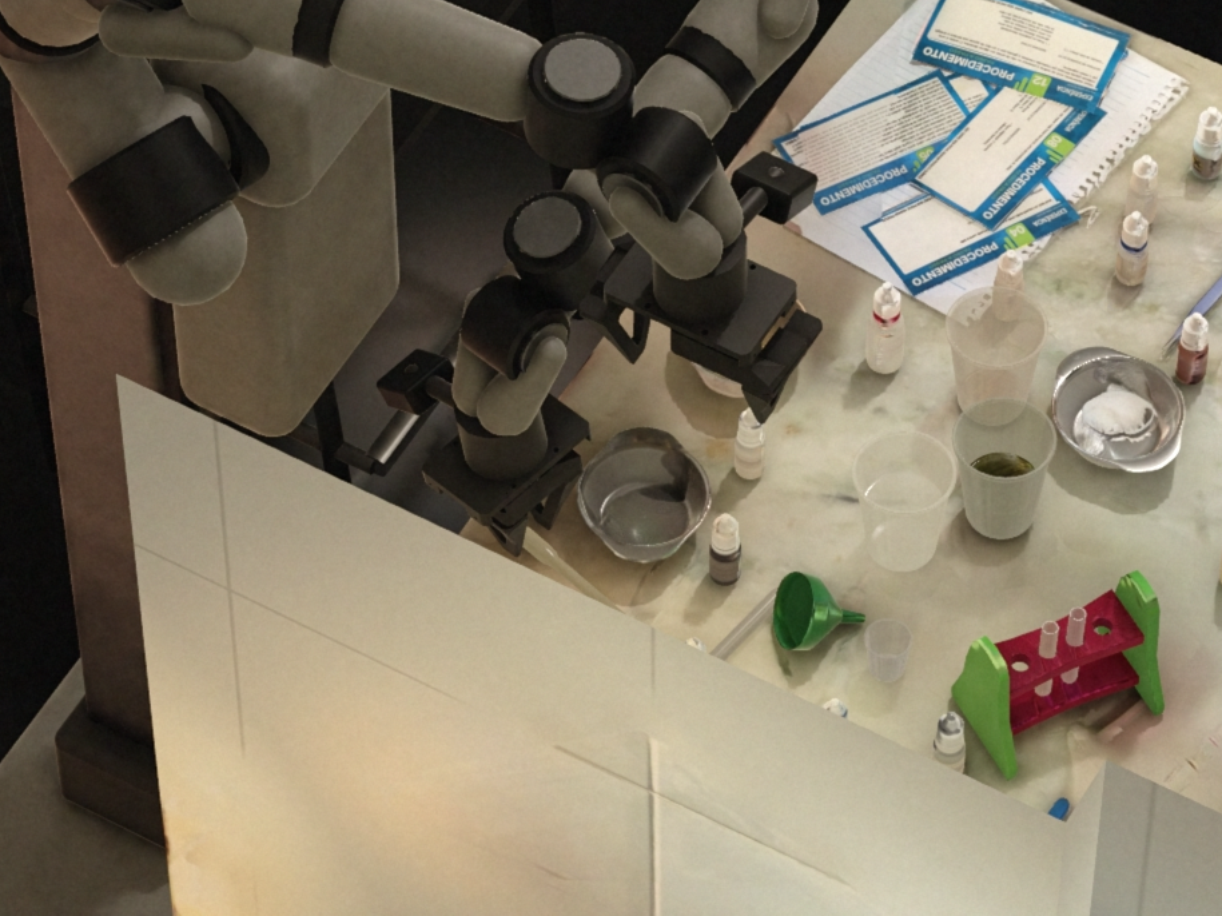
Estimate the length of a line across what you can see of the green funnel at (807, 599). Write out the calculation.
True size ≈ 5.0 cm
Opposite edges: (793, 571), (825, 635)
Size in pixels = √((825 - 793)² + (635 - 571)²) = 72 px
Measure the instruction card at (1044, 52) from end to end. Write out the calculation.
True size ≈ 14.0 cm
Opposite edges: (931, 18), (1113, 73)
Size in pixels = √((1113 - 931)² + (73 - 18)²) = 190 px
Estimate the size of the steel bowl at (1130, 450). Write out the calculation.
True size ≈ 9.2 cm
Opposite edges: (1052, 397), (1184, 421)
Size in pixels = √((1184 - 1052)² + (421 - 397)²) = 134 px
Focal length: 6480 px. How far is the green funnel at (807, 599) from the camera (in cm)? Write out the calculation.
Depth = focal length · true size / size in pixels = 6480 · 5.0 / 72 = 450.0 cm
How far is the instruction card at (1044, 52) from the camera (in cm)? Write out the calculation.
Depth = focal length · true size / size in pixels = 6480 · 14.0 / 190 = 477.5 cm
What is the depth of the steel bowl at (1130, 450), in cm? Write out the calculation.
Depth = focal length · true size / size in pixels = 6480 · 9.2 / 134 = 444.9 cm
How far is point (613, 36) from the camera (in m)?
5.753
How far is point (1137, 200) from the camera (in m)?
4.573
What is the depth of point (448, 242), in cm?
561.6
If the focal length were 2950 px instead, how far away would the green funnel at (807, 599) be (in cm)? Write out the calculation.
Depth = focal length · true size / size in pixels = 2950 · 5.0 / 72 = 204.9 cm
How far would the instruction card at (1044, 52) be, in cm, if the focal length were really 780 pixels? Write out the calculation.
Depth = focal length · true size / size in pixels = 780 · 14.0 / 190 = 57.5 cm
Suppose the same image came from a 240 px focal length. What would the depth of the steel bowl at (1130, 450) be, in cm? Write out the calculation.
Depth = focal length · true size / size in pixels = 240 · 9.2 / 134 = 16.5 cm
